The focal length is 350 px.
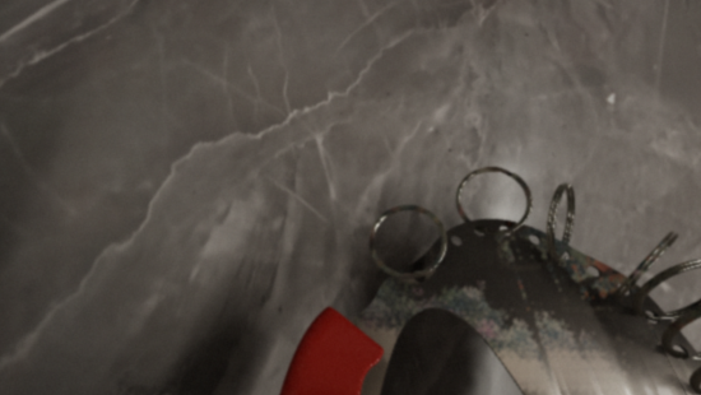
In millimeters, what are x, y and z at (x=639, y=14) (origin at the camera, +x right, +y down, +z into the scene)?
(156, -99, 200)

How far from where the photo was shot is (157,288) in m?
0.131

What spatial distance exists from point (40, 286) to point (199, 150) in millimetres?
76

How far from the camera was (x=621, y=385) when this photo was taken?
10.0cm

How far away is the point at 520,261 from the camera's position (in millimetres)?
117

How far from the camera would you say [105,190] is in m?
0.133

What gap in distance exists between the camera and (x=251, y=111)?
0.150 meters

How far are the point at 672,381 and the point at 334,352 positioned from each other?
0.299 ft

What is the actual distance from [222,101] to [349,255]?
8.6cm

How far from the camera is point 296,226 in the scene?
0.145 meters

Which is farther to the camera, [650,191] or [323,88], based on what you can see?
[650,191]

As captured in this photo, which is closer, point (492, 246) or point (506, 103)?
point (492, 246)

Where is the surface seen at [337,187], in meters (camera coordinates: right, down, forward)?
(-0.006, -0.004, 0.151)

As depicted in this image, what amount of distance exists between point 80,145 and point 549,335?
0.178 meters

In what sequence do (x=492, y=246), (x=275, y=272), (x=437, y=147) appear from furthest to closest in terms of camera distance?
1. (x=437, y=147)
2. (x=275, y=272)
3. (x=492, y=246)

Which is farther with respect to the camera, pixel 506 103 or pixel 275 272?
pixel 506 103

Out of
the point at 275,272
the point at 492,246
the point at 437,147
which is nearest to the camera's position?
the point at 492,246

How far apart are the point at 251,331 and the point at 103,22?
0.146 m

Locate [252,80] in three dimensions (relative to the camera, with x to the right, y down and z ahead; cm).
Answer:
(-4.4, -5.2, 15.3)

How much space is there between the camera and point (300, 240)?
0.473ft

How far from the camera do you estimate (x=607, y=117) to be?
184 millimetres

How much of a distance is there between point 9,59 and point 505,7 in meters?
0.229

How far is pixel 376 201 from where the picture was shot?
0.153m
